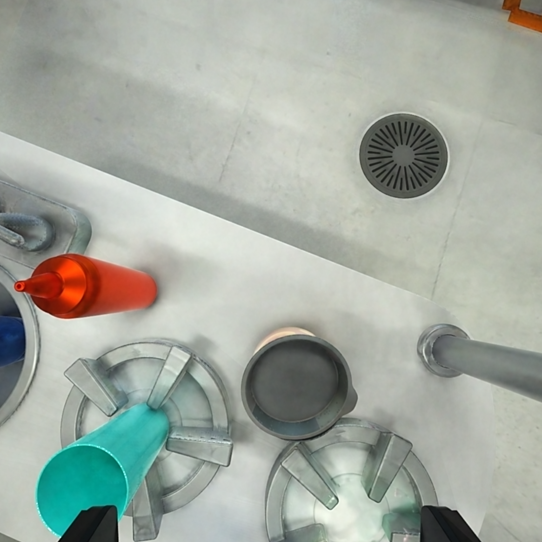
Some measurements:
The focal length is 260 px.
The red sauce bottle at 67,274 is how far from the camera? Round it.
13 cm
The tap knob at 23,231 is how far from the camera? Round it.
19 cm
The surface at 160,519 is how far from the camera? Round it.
18 cm
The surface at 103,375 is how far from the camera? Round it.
20 cm
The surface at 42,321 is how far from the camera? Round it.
22 cm
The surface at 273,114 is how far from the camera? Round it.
72 cm
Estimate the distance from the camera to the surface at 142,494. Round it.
18 cm
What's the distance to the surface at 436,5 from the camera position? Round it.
75 cm
